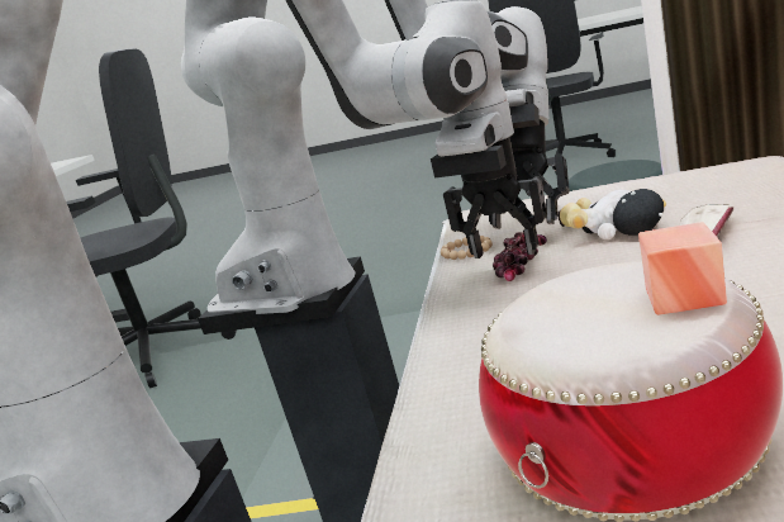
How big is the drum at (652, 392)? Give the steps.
True span ≈ 21.8 cm
Edges: (478, 392), (782, 392)
Apparent span = 782 − 478 = 304 px
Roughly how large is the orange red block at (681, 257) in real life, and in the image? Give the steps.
True span ≈ 6.7 cm
Edges: (677, 225), (690, 310)
Apparent span = √((690 − 677)² + (310 − 225)²) = 86 px
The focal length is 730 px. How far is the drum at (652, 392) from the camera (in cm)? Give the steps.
Depth = focal length × true span ÷ apparent span = 730 × 21.8 ÷ 304 = 52.3 cm
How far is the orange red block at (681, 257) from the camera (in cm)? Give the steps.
Depth = focal length × true span ÷ apparent span = 730 × 6.7 ÷ 86 = 56.9 cm
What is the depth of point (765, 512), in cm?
51.2
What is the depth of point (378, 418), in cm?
112.3
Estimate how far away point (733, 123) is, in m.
1.493
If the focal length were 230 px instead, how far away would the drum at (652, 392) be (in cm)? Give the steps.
Depth = focal length × true span ÷ apparent span = 230 × 21.8 ÷ 304 = 16.5 cm
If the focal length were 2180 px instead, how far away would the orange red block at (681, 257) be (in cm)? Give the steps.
Depth = focal length × true span ÷ apparent span = 2180 × 6.7 ÷ 86 = 169.8 cm
